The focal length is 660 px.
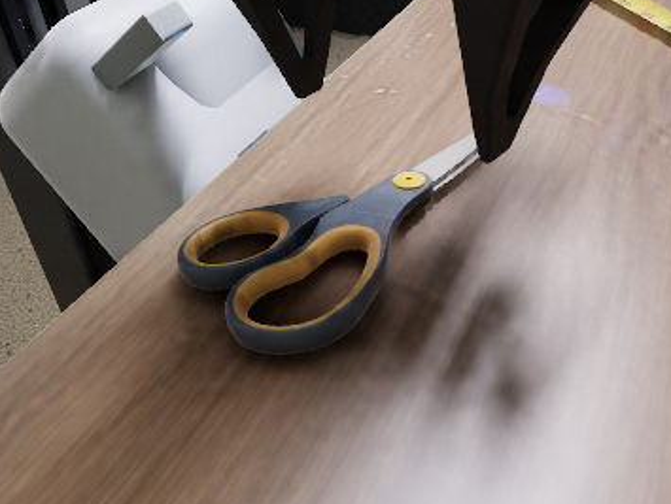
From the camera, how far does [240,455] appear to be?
0.198 m

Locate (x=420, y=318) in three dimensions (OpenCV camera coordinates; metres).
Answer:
(0.030, 0.023, 0.238)

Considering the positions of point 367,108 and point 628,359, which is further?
point 367,108

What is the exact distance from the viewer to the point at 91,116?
2.006 ft

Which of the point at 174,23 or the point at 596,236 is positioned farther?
the point at 174,23

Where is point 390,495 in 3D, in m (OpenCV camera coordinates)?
(0.015, 0.067, 0.186)

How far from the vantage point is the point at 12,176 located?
2.671ft

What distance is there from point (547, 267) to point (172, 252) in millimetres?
150

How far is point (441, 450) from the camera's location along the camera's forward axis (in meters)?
0.196

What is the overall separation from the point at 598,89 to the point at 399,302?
0.197 metres

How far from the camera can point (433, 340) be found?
0.229 m

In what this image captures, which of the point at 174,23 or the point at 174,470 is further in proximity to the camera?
the point at 174,23

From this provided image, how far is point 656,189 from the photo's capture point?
0.287m

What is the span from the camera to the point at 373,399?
8.33 inches

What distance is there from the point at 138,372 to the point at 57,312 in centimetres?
142.3

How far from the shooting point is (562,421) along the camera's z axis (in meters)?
0.202

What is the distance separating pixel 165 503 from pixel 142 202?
50.8cm
